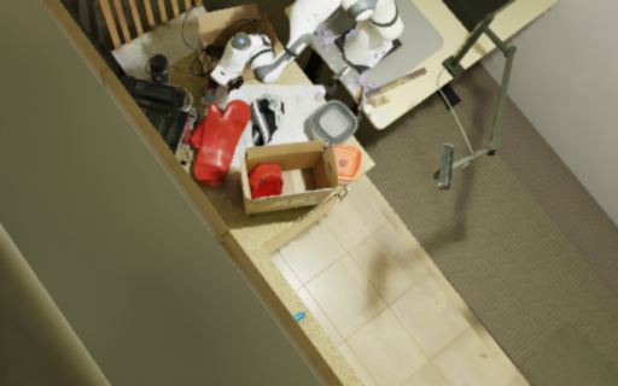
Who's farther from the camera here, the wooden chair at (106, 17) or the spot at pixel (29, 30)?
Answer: The wooden chair at (106, 17).
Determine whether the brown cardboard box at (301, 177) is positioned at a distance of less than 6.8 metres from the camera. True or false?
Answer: True.
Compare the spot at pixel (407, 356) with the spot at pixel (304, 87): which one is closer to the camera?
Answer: The spot at pixel (304, 87).
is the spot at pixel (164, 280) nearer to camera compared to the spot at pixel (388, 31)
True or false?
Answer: True.
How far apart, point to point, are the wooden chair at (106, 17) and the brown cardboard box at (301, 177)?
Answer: 1.06 metres.
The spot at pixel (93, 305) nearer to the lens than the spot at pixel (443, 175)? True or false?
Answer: True.
